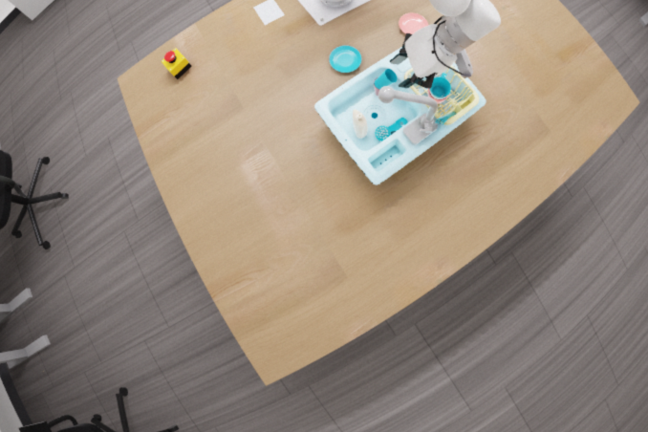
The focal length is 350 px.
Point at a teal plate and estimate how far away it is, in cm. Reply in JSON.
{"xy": [344, 62], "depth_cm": 102.9}
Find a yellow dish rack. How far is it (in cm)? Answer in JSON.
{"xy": [474, 97], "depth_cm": 85.8}
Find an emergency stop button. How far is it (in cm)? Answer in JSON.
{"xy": [173, 61], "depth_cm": 102.6}
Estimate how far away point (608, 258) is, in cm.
145.2
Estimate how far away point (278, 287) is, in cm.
89.8
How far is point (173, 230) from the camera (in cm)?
172.6
